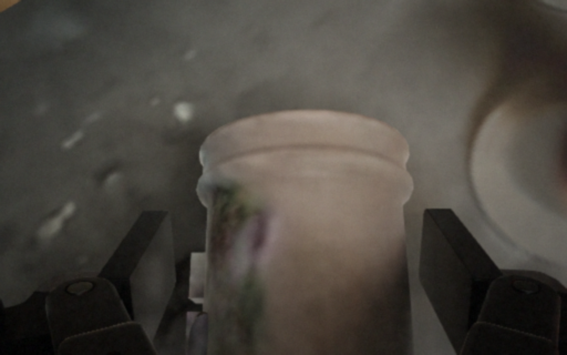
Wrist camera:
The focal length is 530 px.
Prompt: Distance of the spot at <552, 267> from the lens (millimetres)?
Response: 164 mm

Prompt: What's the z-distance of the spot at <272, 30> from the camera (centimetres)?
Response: 19.3 cm

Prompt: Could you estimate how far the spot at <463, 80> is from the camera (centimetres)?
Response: 18.6 cm

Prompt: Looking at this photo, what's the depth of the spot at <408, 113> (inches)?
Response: 7.2 in

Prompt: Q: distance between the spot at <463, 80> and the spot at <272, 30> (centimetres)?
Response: 7.0 cm

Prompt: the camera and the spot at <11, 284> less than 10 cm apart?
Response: Nope

